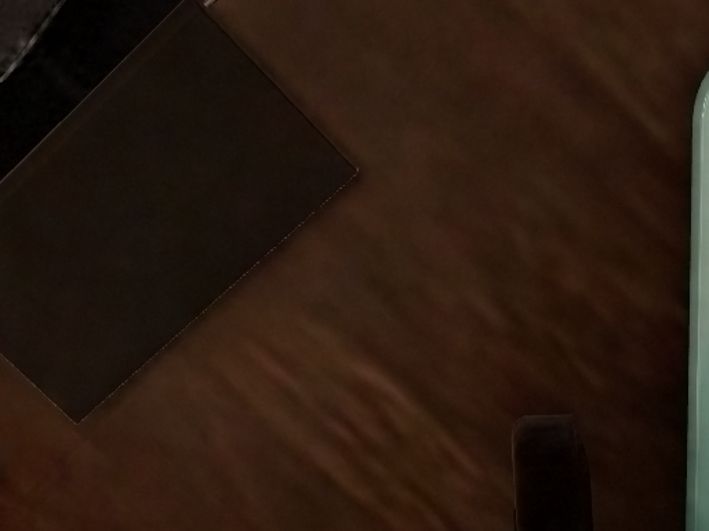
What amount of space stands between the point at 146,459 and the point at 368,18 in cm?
6.4

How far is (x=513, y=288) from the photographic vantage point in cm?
17.5

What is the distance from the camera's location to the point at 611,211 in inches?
6.72

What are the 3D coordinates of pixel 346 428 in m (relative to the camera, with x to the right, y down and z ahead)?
(-0.001, 0.021, 0.183)

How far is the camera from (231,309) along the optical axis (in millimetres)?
180

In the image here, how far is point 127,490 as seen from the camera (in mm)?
189

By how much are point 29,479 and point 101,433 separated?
12 millimetres

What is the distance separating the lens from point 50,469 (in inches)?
7.44

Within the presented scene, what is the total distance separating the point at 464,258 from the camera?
174mm

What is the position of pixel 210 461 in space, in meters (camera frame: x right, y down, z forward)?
(-0.019, 0.025, 0.186)

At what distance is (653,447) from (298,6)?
0.228 feet

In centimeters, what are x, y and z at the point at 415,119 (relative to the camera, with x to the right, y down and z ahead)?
(0.7, -1.7, 17.0)

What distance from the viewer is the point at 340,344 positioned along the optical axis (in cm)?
17.9

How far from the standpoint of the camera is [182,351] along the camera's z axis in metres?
0.182

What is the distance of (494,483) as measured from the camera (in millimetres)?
183
